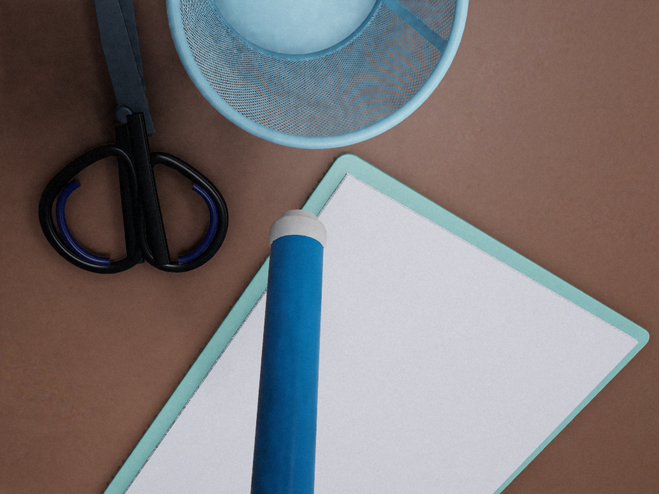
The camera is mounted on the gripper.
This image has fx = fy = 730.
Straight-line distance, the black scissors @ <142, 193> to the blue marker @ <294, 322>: 20cm.
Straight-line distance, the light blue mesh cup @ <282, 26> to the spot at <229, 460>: 26cm.
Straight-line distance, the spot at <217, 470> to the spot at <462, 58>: 28cm.
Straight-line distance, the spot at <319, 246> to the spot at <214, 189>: 17cm.
